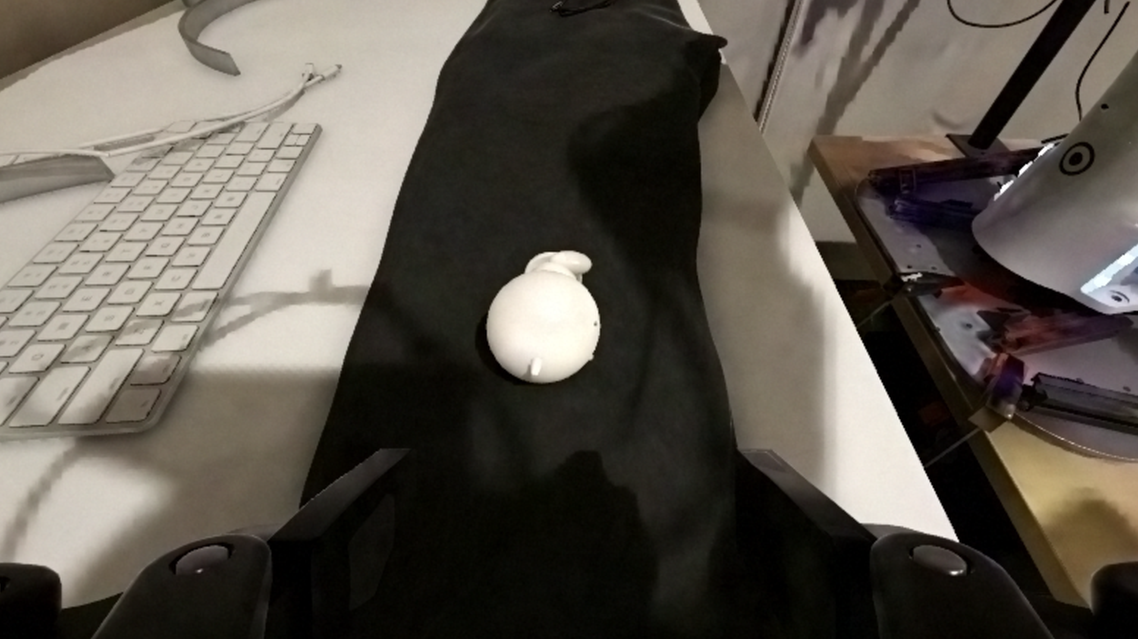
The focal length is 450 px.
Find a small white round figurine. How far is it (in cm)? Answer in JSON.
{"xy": [524, 324], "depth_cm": 16.9}
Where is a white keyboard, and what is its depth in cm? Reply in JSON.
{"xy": [188, 230], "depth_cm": 28.2}
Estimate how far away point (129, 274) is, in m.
0.26
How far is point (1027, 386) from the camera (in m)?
0.42
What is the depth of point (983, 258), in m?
0.55
